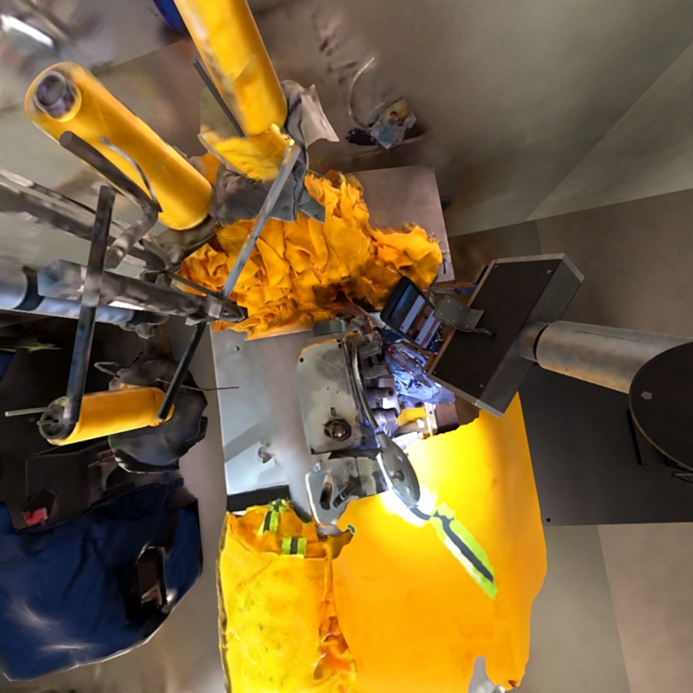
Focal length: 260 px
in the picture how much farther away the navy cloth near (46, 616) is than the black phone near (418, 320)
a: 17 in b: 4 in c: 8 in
a: 17 in

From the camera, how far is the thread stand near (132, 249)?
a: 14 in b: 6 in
a: 14 in

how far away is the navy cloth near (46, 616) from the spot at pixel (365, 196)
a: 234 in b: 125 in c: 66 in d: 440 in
c: 66 in

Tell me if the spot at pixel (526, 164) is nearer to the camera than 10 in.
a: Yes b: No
b: No

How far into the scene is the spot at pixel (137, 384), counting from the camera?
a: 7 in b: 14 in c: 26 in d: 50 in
b: 14 in

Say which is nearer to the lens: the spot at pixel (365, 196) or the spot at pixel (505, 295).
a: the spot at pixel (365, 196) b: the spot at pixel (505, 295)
b: the spot at pixel (505, 295)

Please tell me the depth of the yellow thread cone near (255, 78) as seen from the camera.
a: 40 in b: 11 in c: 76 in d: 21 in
b: 11 in

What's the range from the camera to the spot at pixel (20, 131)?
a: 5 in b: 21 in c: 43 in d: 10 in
b: 21 in

